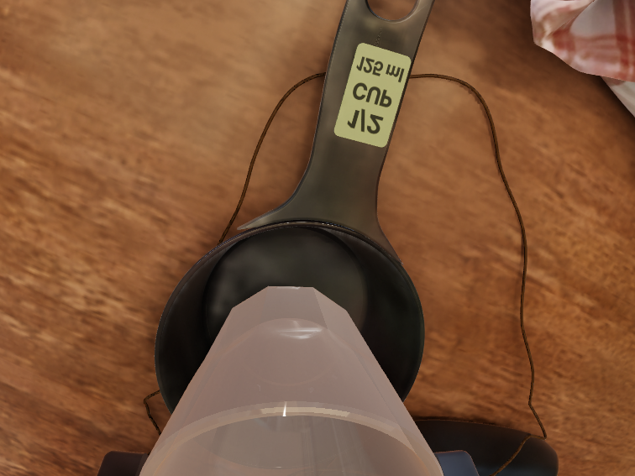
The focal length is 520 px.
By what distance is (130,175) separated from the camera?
0.540 ft

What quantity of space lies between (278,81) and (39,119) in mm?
82

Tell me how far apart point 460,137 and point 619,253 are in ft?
0.29

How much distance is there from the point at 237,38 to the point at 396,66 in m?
0.06

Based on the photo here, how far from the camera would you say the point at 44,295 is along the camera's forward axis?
178mm

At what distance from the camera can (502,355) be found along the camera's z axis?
202mm

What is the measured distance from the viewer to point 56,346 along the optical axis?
0.613ft

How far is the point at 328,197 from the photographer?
0.435 ft

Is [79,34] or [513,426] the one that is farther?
[513,426]

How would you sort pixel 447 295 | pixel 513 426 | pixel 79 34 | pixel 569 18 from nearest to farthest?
pixel 569 18, pixel 79 34, pixel 447 295, pixel 513 426

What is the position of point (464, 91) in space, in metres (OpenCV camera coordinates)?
(0.049, -0.048, 0.162)

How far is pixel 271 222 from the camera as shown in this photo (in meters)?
0.13

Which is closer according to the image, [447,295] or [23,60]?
[23,60]

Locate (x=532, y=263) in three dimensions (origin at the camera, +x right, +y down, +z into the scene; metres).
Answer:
(0.083, 0.010, 0.188)

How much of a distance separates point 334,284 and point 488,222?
2.35 inches

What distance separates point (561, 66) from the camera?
0.528ft

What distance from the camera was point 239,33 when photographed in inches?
5.94
